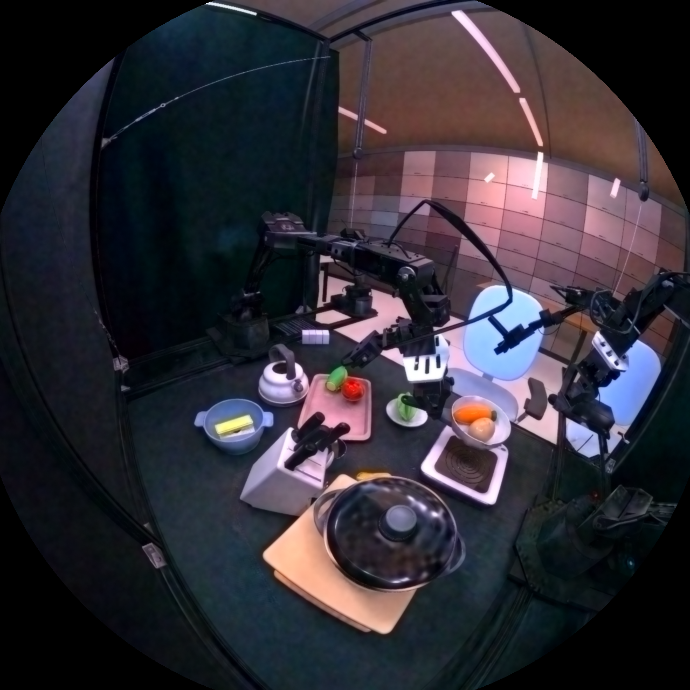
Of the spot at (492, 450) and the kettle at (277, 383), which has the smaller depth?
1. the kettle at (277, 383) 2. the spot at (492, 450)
2. the spot at (492, 450)
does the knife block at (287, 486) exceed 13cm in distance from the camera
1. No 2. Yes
2. Yes
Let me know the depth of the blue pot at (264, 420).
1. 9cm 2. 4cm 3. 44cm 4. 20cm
3. 44cm
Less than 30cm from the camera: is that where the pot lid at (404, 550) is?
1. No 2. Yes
2. Yes
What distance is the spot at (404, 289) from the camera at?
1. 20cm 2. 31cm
2. 31cm
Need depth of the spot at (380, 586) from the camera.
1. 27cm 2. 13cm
2. 13cm
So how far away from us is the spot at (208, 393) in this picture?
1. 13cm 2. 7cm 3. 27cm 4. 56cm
4. 56cm
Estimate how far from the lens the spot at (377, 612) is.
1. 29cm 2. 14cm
2. 14cm
